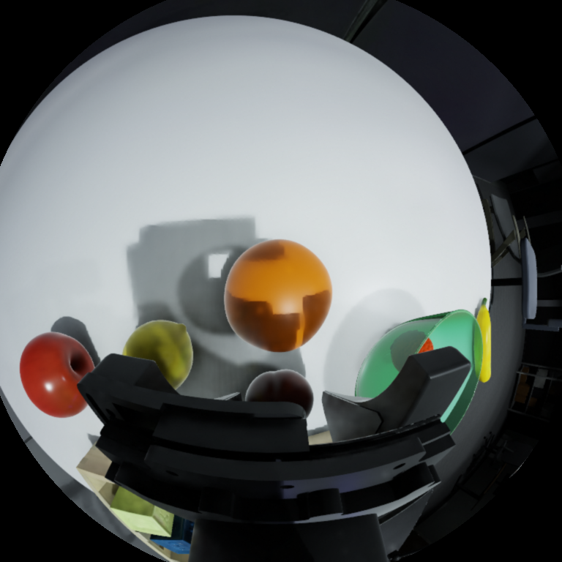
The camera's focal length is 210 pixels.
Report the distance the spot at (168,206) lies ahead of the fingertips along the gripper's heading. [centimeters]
That'd be 6.4 cm.

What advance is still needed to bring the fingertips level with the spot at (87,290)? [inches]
It's 0.8 in.

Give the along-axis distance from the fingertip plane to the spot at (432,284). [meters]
That'd be 0.098 m.

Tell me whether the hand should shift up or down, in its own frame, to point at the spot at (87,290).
Move up.

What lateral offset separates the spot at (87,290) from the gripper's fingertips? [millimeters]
Close to 179 mm to the left.

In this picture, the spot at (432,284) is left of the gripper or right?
Easy: right.

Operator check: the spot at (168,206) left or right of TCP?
Left, I think.

